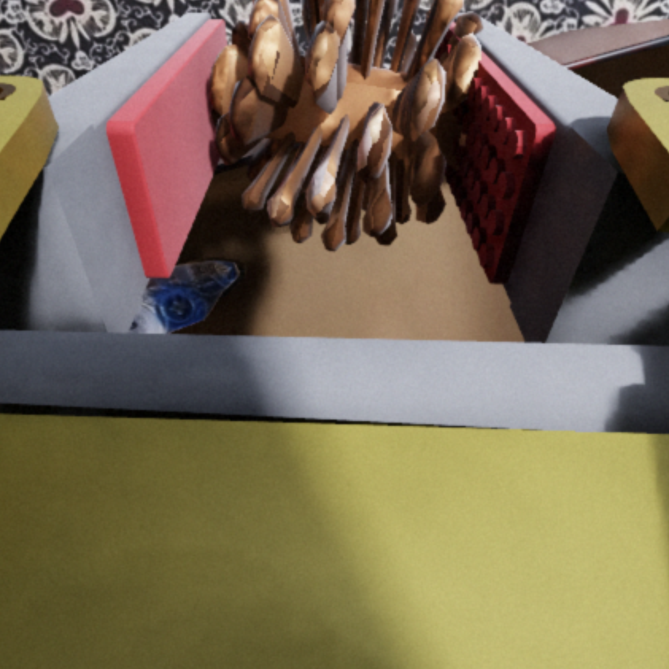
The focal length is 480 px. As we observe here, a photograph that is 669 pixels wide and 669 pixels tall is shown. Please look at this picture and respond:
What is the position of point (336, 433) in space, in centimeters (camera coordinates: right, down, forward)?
(0.0, 0.4, 2.1)

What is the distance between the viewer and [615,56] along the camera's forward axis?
13.0 centimetres

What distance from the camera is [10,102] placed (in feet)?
0.117

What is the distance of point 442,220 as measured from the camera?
259 millimetres

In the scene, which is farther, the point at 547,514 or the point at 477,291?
the point at 477,291

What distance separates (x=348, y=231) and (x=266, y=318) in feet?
0.641

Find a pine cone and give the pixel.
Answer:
(406, 134)

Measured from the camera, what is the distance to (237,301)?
0.904 ft

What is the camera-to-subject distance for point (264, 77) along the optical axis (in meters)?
0.064

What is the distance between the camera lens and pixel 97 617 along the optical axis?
1.6 cm

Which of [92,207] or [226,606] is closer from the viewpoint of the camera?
[226,606]

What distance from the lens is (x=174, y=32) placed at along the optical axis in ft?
0.239

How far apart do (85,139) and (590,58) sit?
0.469ft

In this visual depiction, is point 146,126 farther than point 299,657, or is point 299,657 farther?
point 146,126

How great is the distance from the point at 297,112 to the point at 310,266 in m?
0.191

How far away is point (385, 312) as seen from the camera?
286 mm

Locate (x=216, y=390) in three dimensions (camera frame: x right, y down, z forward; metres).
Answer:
(-0.006, 0.002, 0.023)

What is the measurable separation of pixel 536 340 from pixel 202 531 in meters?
0.046
